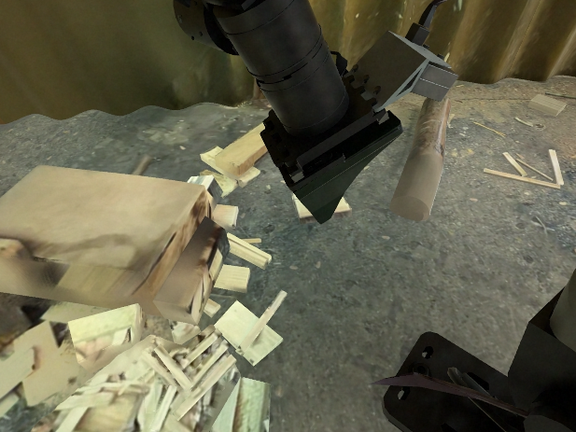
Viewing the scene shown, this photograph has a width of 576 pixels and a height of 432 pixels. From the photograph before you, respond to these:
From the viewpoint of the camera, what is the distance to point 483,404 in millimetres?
196

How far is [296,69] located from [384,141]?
9.2 cm

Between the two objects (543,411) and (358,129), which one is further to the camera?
(358,129)

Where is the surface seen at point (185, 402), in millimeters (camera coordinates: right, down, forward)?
(-67, 122, 252)

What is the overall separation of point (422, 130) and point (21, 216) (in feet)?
1.351

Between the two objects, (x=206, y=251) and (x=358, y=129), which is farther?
(x=206, y=251)

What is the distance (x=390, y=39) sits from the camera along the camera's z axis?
0.299m

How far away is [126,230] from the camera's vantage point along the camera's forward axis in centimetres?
30.2

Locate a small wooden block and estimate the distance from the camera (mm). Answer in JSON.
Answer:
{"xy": [535, 103], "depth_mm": 494}

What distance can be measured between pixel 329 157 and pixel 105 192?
0.198 metres

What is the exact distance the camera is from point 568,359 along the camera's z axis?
13.7 centimetres

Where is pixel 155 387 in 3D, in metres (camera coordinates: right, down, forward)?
(-0.092, 0.119, 0.266)

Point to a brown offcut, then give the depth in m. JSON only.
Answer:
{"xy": [193, 285], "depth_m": 0.297}

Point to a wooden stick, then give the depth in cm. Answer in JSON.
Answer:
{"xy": [423, 174], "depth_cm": 38.1}

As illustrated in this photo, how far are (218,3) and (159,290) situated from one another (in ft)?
0.681

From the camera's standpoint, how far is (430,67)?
278 mm

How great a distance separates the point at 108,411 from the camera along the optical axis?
0.838 feet

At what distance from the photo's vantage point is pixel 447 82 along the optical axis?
29.2 cm

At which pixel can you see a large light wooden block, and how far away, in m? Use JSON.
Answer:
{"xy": [60, 218], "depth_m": 0.318}

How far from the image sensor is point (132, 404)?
10.11 inches
